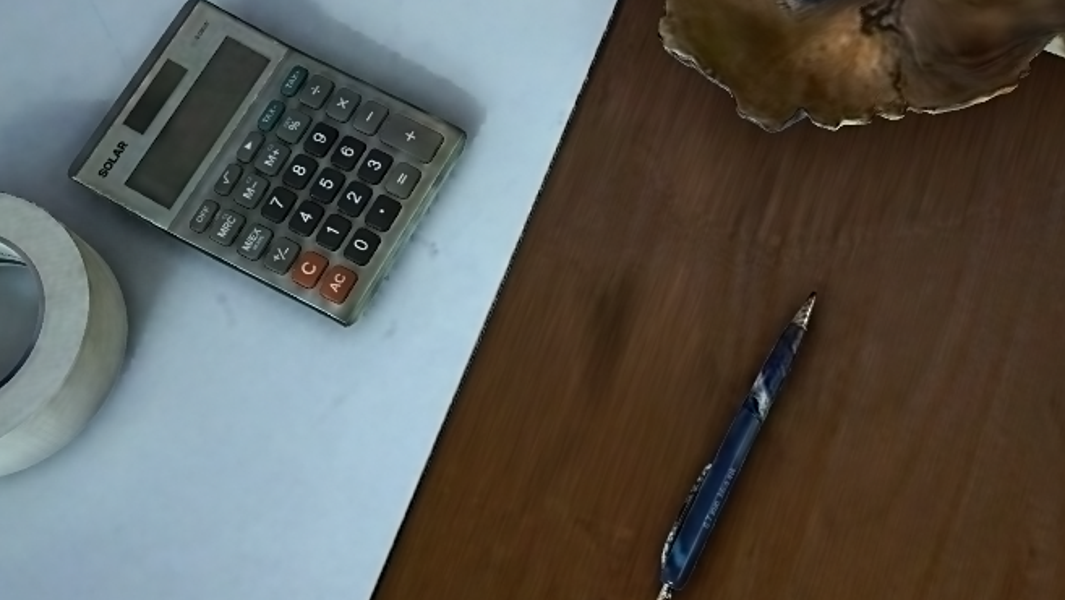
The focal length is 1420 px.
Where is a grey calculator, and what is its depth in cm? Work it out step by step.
Position in the image: (299, 172)
Endpoints: (126, 84), (413, 233)
Span in pixels = sqrt((413 - 126)^2 + (233 - 84)^2) = 323 px
Physical span ≈ 14.4 cm
Distance = focal length * physical span / span in pixels = 1420 * 14.4 / 323 = 63.3 cm
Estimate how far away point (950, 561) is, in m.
0.56
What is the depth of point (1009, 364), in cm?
59.0
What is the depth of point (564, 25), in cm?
65.3
